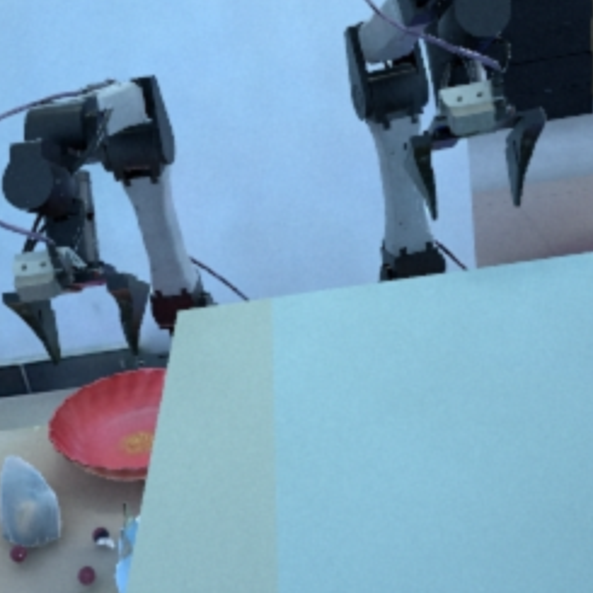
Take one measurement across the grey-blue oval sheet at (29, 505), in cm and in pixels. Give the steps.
True span ≈ 10.2 cm
Edge pixels: (29, 464), (29, 546)
Span in the image = 546 − 464 = 82 px
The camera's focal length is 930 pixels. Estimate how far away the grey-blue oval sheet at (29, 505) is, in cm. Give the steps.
Distance from the camera = focal length × true span ÷ span in the image = 930 × 10.2 ÷ 82 = 115.7 cm
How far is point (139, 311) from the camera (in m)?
1.028
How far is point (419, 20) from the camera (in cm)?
103.0
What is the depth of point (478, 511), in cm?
61.7
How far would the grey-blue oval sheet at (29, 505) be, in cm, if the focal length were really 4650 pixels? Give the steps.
Distance from the camera = focal length × true span ÷ span in the image = 4650 × 10.2 ÷ 82 = 578.4 cm
